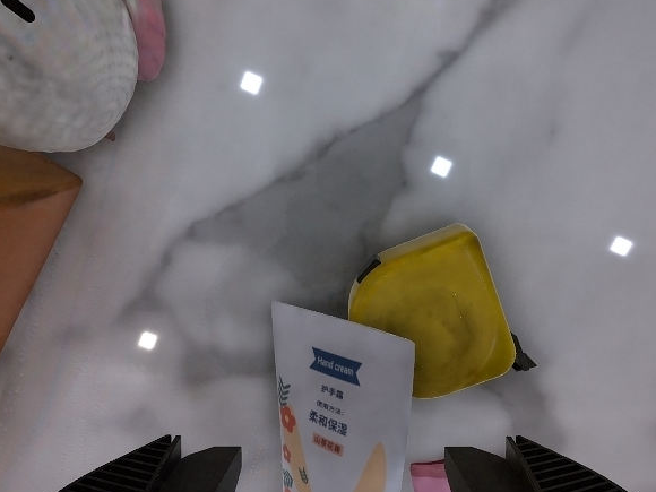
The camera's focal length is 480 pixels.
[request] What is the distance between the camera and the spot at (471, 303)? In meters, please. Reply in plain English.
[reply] Looking through the camera, the spot at (471, 303) is about 0.151 m away.
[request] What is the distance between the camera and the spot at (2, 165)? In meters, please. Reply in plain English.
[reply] Looking through the camera, the spot at (2, 165) is about 0.142 m away.
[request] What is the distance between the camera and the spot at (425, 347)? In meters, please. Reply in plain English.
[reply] Looking through the camera, the spot at (425, 347) is about 0.156 m away.
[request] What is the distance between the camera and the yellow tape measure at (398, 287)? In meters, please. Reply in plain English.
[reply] Looking through the camera, the yellow tape measure at (398, 287) is about 0.151 m away.
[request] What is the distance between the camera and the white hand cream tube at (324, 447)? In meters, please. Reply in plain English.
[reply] Looking through the camera, the white hand cream tube at (324, 447) is about 0.158 m away.
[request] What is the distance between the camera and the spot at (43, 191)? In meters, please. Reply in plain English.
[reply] Looking through the camera, the spot at (43, 191) is about 0.143 m away.
